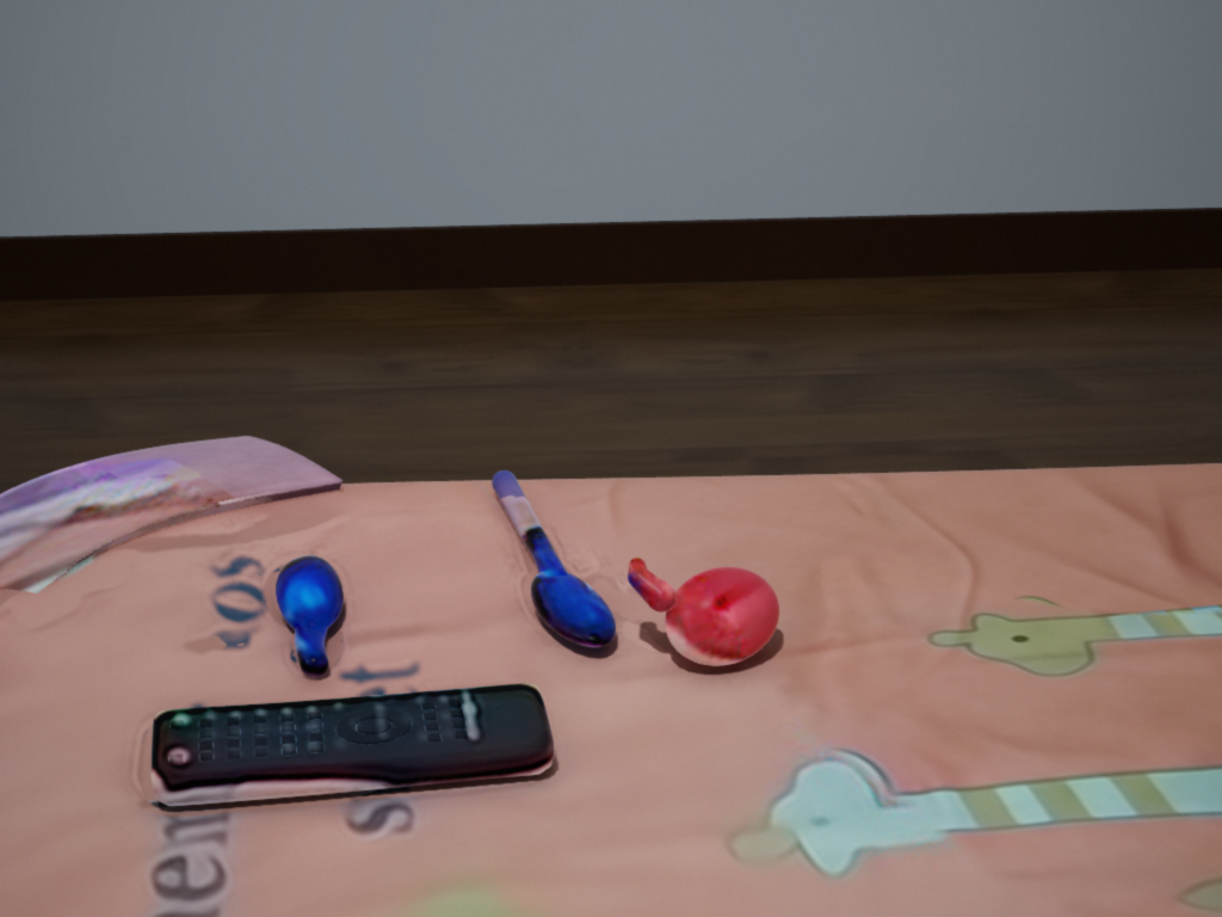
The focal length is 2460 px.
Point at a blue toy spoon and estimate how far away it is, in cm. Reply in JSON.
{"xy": [304, 580], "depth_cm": 115.9}
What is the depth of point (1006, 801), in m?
1.014
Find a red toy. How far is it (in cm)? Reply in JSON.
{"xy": [695, 613], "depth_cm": 110.1}
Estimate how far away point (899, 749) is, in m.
1.057
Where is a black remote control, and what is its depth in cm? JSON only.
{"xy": [245, 736], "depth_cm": 104.2}
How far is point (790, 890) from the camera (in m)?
0.950
